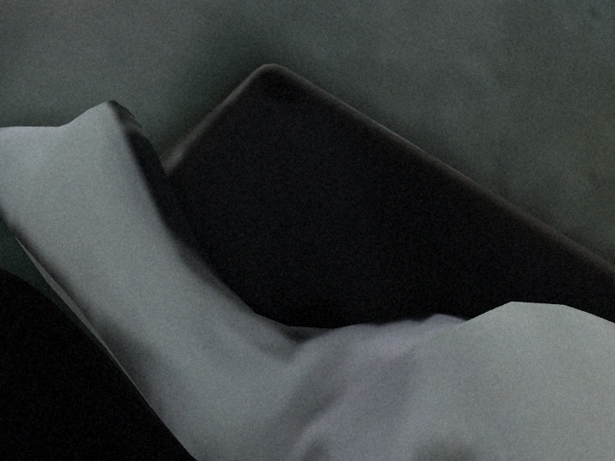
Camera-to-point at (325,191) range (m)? 0.199
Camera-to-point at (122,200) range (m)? 0.181
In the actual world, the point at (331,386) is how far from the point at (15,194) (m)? 0.095
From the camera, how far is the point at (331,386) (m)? 0.161
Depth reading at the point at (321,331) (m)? 0.173
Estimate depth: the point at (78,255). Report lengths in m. 0.174
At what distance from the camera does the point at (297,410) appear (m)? 0.161
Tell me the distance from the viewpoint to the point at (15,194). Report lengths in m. 0.182
